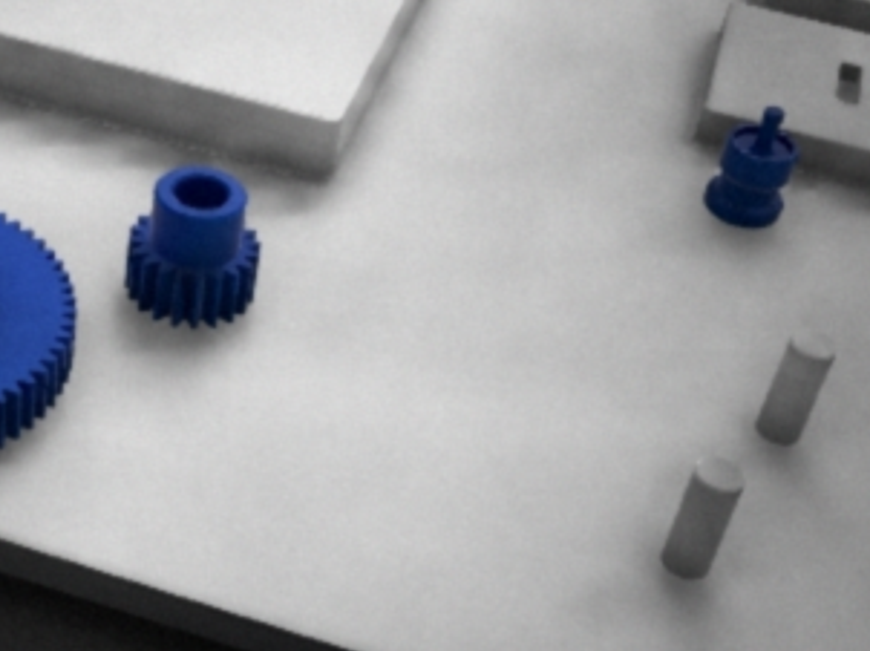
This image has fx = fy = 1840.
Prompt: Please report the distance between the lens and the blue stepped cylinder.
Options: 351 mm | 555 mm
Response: 351 mm

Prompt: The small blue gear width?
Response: 22 mm

